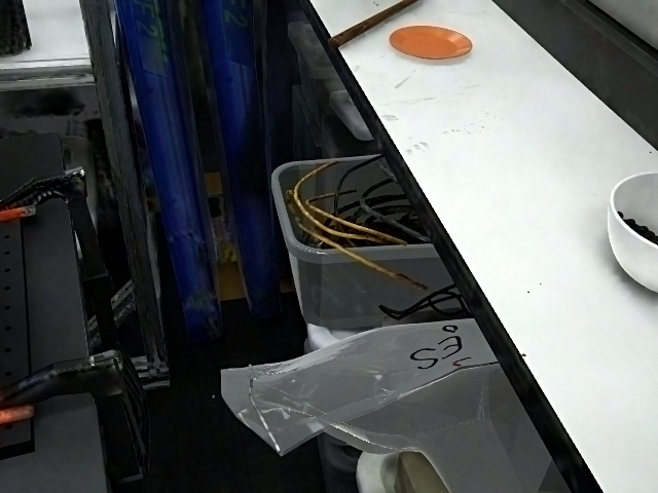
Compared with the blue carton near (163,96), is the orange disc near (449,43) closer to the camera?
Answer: yes
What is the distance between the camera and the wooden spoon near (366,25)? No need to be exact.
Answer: ~90 cm
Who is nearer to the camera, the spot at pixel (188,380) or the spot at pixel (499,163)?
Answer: the spot at pixel (499,163)
